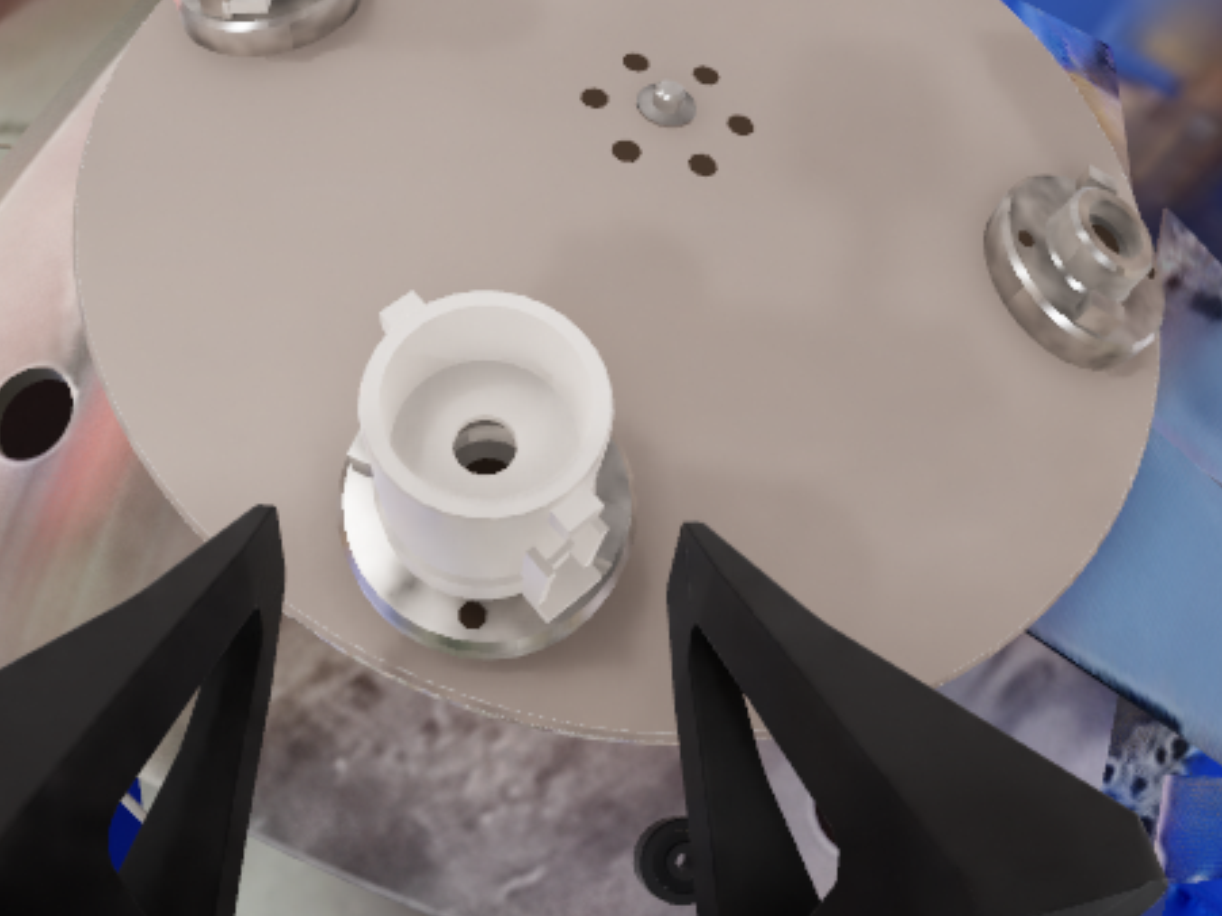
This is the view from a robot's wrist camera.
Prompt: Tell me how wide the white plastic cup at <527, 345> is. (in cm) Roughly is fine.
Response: 3

